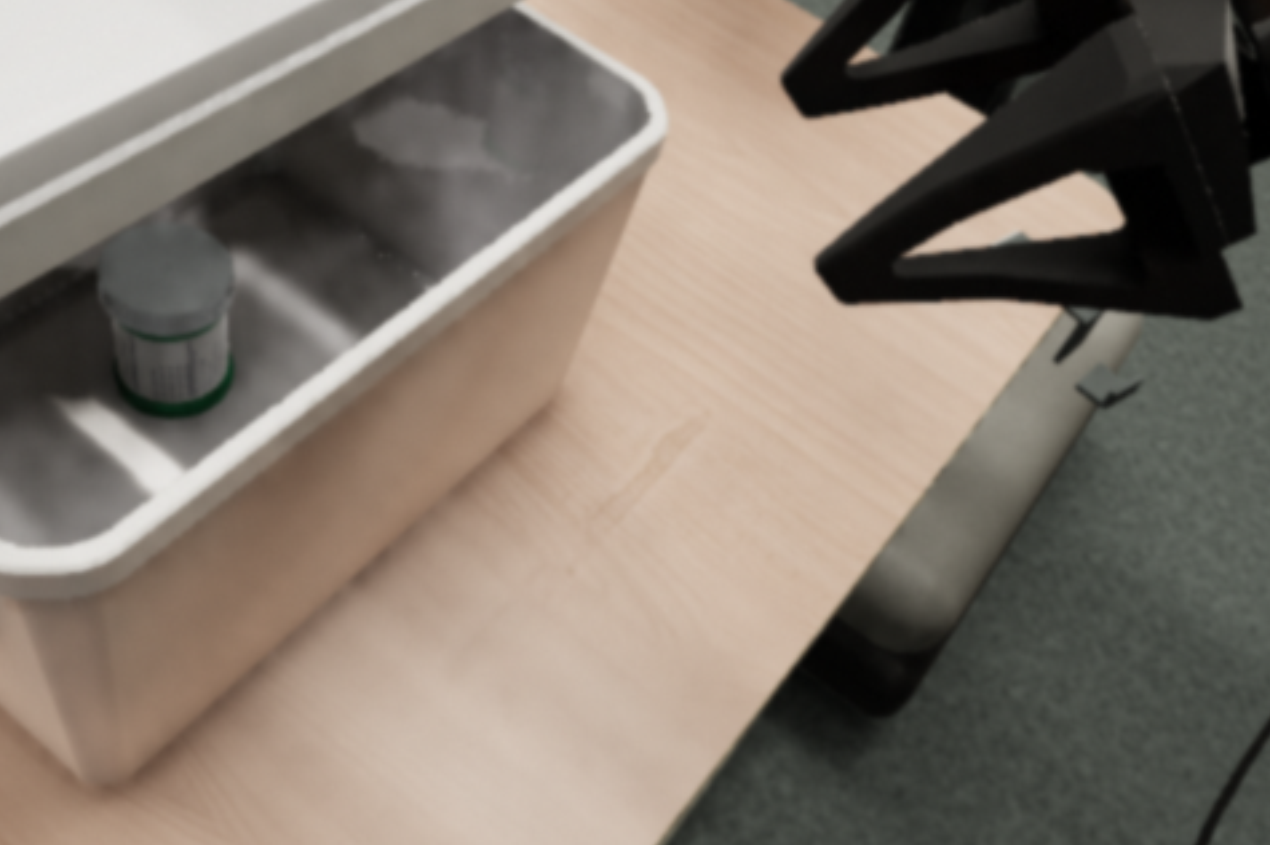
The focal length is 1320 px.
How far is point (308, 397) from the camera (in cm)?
30.0
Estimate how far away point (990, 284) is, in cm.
27.3
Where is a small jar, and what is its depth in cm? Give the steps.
Pixel: (177, 365)
Endpoints: (112, 370), (232, 364)
Apparent size = √((232 − 112)² + (370 − 364)²) = 120 px
True size ≈ 3.9 cm
Distance from the camera = focal length × true size ÷ apparent size = 1320 × 3.9 ÷ 120 = 42.9 cm
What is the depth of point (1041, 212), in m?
0.615
